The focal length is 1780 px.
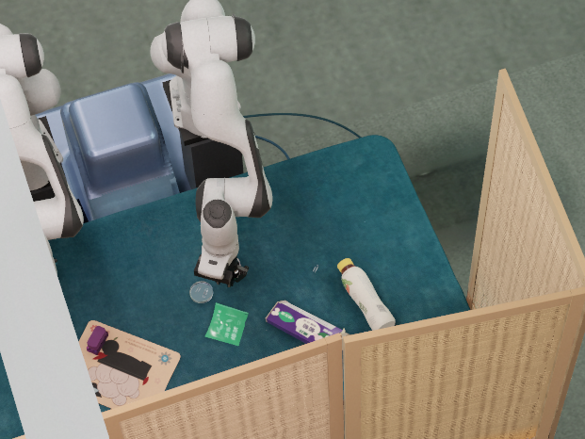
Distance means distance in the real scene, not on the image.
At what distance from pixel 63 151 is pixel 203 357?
1.015 meters

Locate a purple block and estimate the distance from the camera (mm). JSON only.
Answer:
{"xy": [98, 336], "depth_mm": 4473}

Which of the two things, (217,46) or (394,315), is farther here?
(394,315)

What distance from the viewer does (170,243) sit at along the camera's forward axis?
4649 millimetres

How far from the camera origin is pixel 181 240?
465.3 centimetres

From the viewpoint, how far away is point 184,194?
4722 mm

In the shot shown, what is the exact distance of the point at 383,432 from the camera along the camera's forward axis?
391.4 cm

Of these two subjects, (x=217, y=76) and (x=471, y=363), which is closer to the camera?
(x=471, y=363)

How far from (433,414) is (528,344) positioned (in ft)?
1.092

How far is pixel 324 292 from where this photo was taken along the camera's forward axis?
4.570 m

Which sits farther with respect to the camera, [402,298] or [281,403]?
[402,298]

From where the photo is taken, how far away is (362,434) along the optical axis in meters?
3.893

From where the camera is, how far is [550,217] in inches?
143.50

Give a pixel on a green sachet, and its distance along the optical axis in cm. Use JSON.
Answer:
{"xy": [232, 321], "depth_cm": 452.8}

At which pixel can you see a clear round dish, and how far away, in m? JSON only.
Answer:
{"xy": [199, 300], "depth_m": 4.564}

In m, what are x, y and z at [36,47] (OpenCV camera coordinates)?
(-0.593, -0.398, 4.114)

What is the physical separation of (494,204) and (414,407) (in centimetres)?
55.2

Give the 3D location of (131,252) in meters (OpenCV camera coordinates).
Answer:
(-0.420, 0.085, 4.639)

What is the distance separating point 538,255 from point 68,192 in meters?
1.122

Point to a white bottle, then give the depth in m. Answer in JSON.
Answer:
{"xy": [380, 317], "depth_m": 4.460}

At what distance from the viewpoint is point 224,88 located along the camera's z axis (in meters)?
4.139
